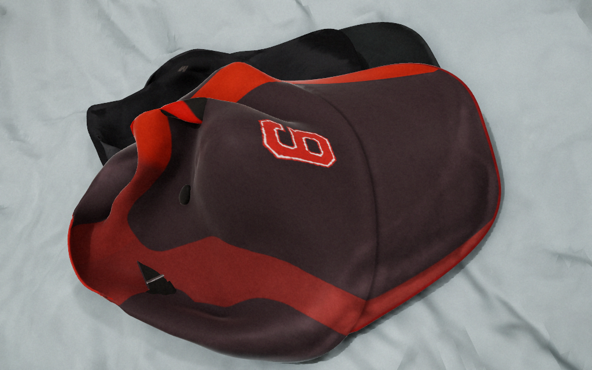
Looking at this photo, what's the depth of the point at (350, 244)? About 28.2 cm.
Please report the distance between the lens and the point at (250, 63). About 43.7 cm.
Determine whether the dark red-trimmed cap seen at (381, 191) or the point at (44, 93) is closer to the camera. The dark red-trimmed cap seen at (381, 191).
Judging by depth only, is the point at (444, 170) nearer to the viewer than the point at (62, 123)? Yes.
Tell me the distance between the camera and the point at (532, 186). About 30.4 cm.
